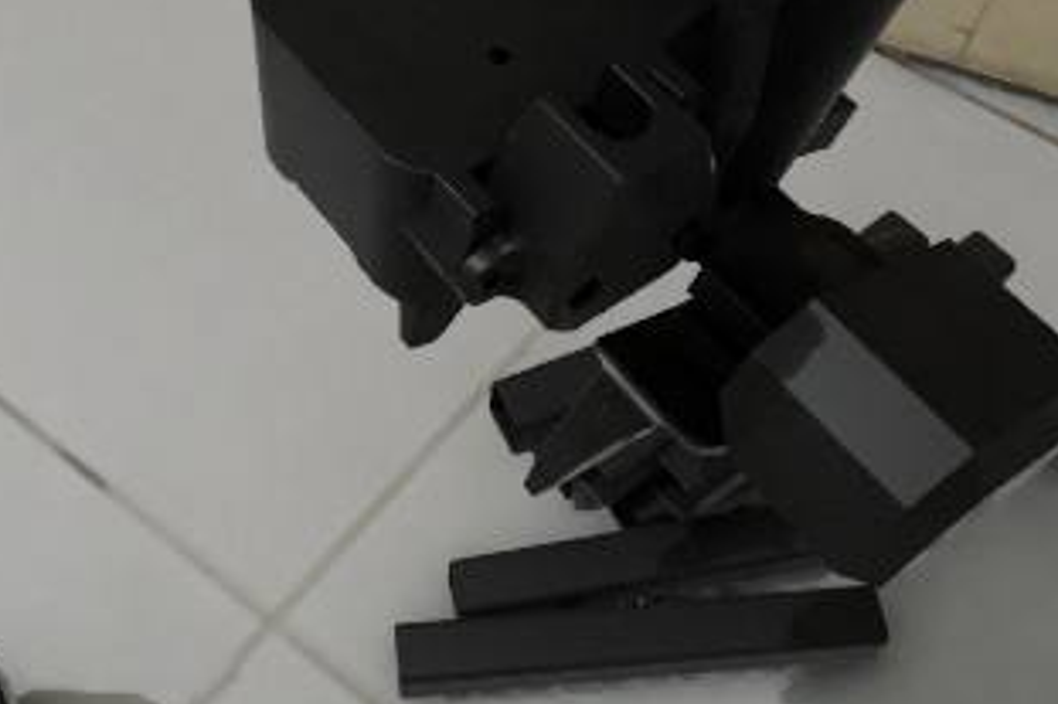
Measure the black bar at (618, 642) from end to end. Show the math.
True size: about 17.0 cm
Endpoints: (398, 661), (884, 620)
Size in pixels = sqrt((884 - 398)^2 + (661 - 620)^2) = 488 px
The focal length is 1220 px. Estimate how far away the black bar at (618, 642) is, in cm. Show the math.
Distance from the camera = focal length * true size / size in pixels = 1220 * 17.0 / 488 = 42.5 cm
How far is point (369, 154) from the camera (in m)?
0.163
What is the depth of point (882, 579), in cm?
19.2
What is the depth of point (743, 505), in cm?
47.2
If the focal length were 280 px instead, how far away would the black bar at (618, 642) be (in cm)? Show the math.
Distance from the camera = focal length * true size / size in pixels = 280 * 17.0 / 488 = 9.8 cm
